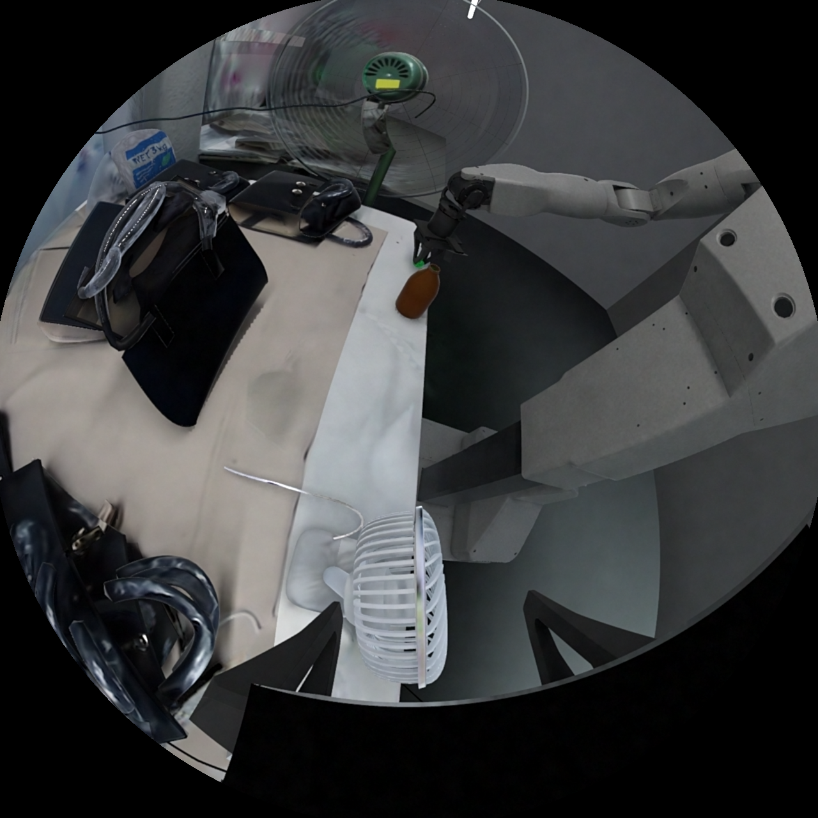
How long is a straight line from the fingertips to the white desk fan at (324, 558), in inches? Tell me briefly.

I estimate 9.2 in.

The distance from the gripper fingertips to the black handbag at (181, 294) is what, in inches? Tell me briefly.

The black handbag at (181, 294) is 15.2 in away.

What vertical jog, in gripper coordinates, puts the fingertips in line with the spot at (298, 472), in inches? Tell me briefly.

The gripper should go 1.1 in down.

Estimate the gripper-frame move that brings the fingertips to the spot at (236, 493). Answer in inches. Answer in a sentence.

Move the gripper 9.1 in to the left, 1.7 in down and 7.6 in forward.

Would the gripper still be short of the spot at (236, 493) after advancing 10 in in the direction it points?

No

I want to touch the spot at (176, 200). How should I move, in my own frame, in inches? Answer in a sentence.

I'd say 10.6 in to the left, 12.1 in up and 4.7 in forward.

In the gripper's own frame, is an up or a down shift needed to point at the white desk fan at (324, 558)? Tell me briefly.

You'd move down.

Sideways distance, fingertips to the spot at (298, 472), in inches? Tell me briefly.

Looks like 6.2 in to the left.

